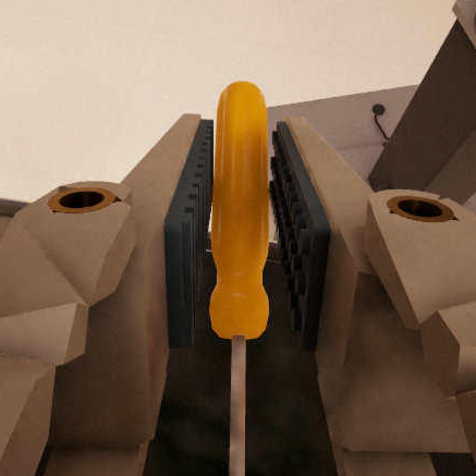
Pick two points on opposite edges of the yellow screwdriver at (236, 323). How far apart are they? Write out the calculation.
Real size: about 1.1 cm
Edges: (211, 323), (266, 323)
Size in pixels = 266 - 211 = 55 px
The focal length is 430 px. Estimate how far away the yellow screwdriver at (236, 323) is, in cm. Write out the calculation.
Distance = focal length * real size / size in pixels = 430 * 1.1 / 55 = 8.6 cm
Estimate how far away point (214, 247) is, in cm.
9.7
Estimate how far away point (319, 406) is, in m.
0.13
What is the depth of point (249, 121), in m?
0.11
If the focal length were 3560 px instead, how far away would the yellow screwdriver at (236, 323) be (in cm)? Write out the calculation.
Distance = focal length * real size / size in pixels = 3560 * 1.1 / 55 = 71.2 cm
